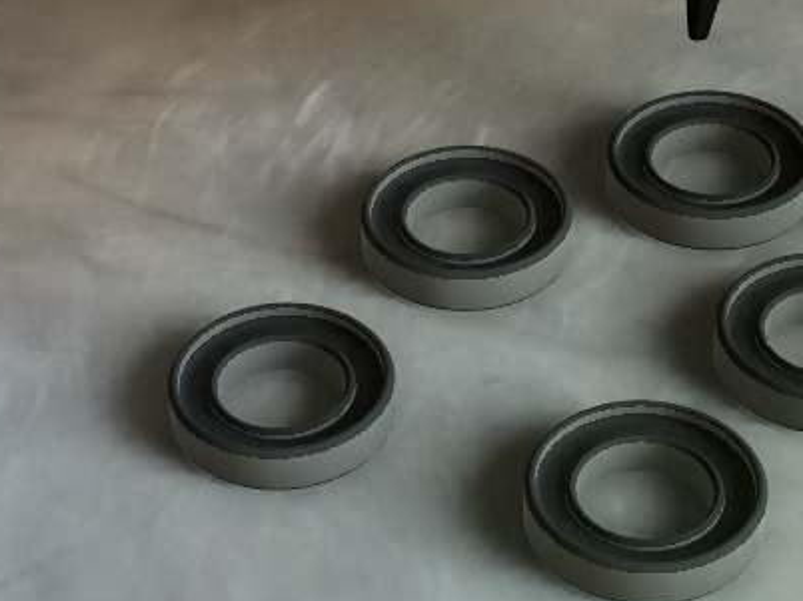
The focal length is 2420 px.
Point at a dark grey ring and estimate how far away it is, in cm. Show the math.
Pixel: (556, 520)
Edges: (523, 502), (766, 502)
Size in pixels = 766 − 523 = 243 px
Actual size ≈ 7.3 cm
Distance from the camera = focal length × actual size / size in pixels = 2420 × 7.3 / 243 = 72.7 cm
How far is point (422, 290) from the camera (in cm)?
82.7
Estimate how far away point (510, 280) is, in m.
0.821
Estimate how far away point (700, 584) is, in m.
0.719
